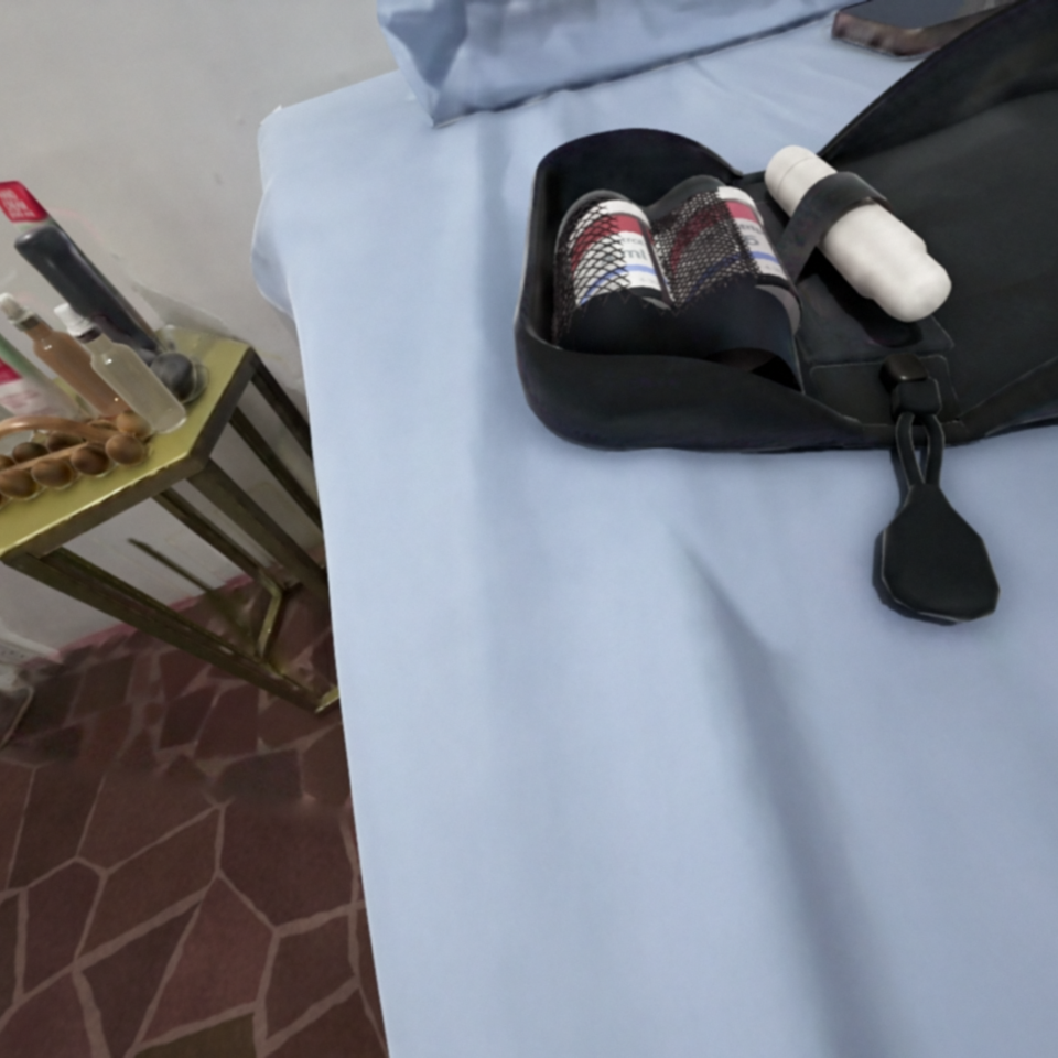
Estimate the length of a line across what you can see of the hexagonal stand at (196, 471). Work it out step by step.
Actual size ≈ 35.4 cm
Edge pixels: (124, 622), (255, 350)
Size in the image = √((255 - 124)² + (622 - 350)²) = 302 px
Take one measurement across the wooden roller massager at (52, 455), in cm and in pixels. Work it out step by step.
Actual size ≈ 6.9 cm
Edge pixels: (39, 415), (62, 485)
Size in the image = √((62 - 39)² + (485 - 415)²) = 74 px
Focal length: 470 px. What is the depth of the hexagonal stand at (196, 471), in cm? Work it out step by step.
Distance from the camera = focal length · actual size / size in the image = 470 · 35.4 / 302 = 55.1 cm
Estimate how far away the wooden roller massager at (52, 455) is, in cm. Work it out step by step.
Distance from the camera = focal length · actual size / size in the image = 470 · 6.9 / 74 = 43.8 cm
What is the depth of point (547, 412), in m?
0.12
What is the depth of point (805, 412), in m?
0.10
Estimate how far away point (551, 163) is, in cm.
17.8
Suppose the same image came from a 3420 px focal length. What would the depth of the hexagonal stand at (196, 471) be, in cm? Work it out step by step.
Distance from the camera = focal length · actual size / size in the image = 3420 · 35.4 / 302 = 400.9 cm
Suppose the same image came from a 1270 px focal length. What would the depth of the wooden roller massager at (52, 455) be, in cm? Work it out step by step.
Distance from the camera = focal length · actual size / size in the image = 1270 · 6.9 / 74 = 118.4 cm
